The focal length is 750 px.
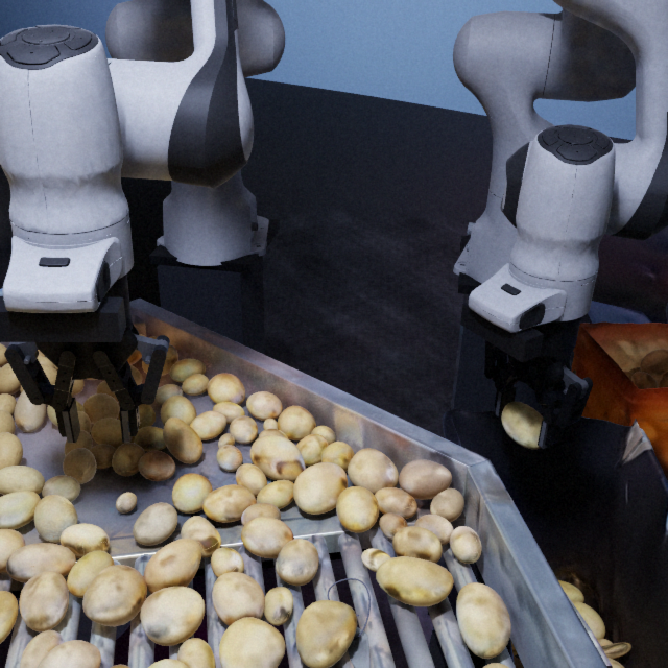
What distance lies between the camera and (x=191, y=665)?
553 mm

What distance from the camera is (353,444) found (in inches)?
31.74

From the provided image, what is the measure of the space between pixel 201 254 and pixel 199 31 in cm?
59.7

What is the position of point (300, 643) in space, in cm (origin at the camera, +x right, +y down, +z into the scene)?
(-2.6, 23.7, 57.0)

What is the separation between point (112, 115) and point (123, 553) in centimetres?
38.2

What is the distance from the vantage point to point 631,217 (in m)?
0.768

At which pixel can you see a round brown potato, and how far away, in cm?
(151,460), 75.0 cm

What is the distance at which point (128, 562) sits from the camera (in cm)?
67.3

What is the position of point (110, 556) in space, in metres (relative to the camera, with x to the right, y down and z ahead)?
(-0.195, 0.194, 0.649)

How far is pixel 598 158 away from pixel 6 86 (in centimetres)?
49.4

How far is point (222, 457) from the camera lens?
30.15 inches

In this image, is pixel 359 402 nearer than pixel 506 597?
No

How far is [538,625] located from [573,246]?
1.128 ft

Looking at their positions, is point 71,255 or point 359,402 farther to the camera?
point 359,402

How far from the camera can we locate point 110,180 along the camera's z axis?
0.553 m

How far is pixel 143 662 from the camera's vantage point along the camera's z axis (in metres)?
0.578

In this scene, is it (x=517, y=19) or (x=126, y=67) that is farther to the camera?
(x=517, y=19)

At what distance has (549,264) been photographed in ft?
2.377
